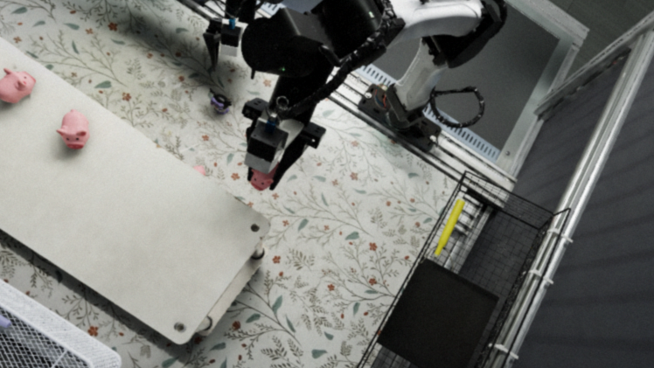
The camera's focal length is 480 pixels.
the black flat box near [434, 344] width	0.138 m
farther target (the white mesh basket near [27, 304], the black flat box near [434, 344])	The black flat box
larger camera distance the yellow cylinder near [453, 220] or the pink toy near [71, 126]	The yellow cylinder
